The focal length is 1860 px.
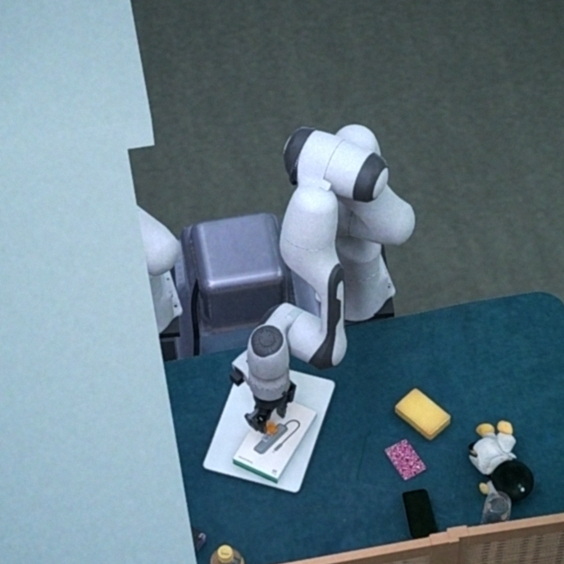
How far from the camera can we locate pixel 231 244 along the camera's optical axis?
14.499 feet

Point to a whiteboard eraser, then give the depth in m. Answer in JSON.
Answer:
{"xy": [411, 503], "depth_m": 4.033}

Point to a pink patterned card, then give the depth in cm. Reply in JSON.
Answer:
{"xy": [397, 454], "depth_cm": 412.6}

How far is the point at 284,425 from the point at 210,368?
0.242 metres

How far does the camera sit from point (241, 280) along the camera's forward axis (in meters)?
4.368

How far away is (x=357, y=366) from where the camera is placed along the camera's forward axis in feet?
13.975

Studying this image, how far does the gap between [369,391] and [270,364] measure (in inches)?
17.49

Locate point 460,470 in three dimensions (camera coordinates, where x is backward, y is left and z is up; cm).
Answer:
(-410.4, -39.4, -41.6)

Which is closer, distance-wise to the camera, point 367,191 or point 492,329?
point 367,191

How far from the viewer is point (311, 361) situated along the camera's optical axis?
389.7cm

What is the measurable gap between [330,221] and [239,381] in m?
0.476

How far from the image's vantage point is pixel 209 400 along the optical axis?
4.215 metres

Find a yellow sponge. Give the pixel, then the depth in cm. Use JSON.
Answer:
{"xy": [420, 407], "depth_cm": 416.1}

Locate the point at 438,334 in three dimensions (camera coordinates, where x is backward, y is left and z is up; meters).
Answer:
(-4.304, -0.362, -0.121)

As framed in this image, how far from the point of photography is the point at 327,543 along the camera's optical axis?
4009 mm

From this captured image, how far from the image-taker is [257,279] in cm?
437.2

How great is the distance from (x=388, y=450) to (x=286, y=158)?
0.763 metres

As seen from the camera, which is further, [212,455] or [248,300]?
[248,300]

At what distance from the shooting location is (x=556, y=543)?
3005 millimetres

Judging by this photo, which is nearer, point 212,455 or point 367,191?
point 367,191
